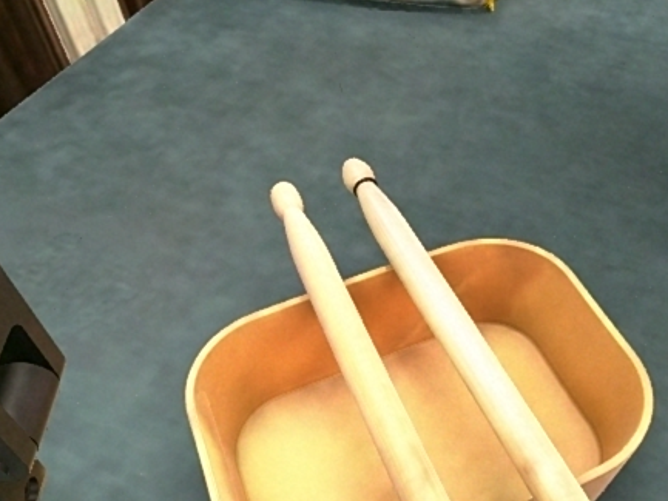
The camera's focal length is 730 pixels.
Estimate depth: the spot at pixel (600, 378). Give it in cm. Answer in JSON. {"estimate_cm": 29.5}
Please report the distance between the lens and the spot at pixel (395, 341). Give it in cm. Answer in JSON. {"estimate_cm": 33.9}
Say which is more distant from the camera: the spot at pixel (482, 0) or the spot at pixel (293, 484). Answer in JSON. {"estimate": "spot at pixel (482, 0)"}
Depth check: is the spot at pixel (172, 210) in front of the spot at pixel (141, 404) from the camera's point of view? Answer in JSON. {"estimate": false}
